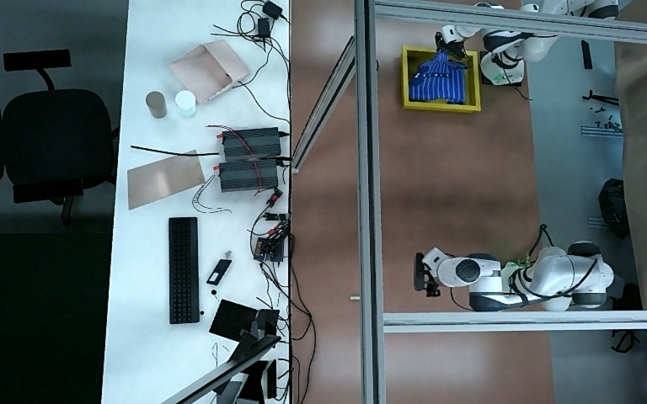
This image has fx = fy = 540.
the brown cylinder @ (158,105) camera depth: 2.21 m.
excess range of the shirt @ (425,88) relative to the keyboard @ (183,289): 0.37 m.
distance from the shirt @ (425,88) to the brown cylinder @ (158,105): 1.21 m.
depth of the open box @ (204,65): 2.42 m.
